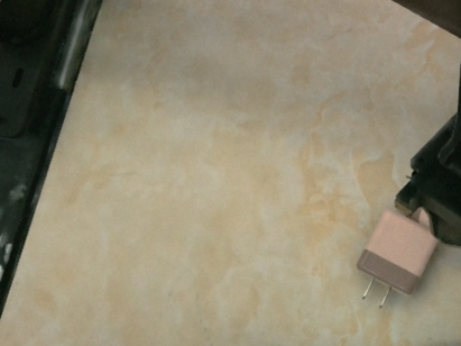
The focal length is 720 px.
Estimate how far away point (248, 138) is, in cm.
53.7
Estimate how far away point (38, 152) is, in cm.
55.3
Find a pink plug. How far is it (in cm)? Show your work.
Pixel: (394, 243)
Edges: (364, 248), (420, 276)
Size in the image = √((420 - 364)² + (276 - 248)²) = 63 px
True size ≈ 4.1 cm
Distance = focal length · true size / size in the image = 720 · 4.1 / 63 = 46.9 cm
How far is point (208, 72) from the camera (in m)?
0.552
